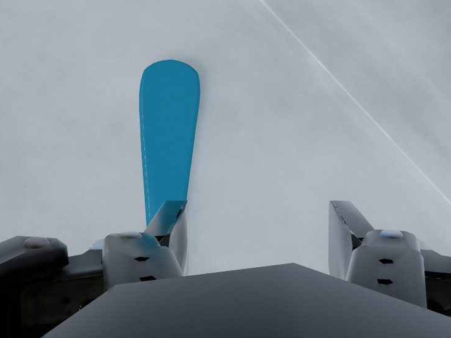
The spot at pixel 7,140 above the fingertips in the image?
Yes.
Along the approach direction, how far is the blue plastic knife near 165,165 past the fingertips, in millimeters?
56 millimeters from the fingertips.
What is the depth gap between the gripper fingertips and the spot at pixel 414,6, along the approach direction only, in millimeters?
Around 10 millimeters to go.
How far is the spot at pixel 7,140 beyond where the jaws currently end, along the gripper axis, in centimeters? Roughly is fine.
That'd be 6 centimeters.
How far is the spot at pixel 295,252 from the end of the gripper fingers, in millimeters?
Around 73 millimeters to the spot at pixel 295,252.
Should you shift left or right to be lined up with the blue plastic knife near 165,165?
Left!
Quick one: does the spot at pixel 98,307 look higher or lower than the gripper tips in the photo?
The spot at pixel 98,307 is lower in the photo.
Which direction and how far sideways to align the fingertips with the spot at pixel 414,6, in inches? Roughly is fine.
Should be 2 inches to the right.
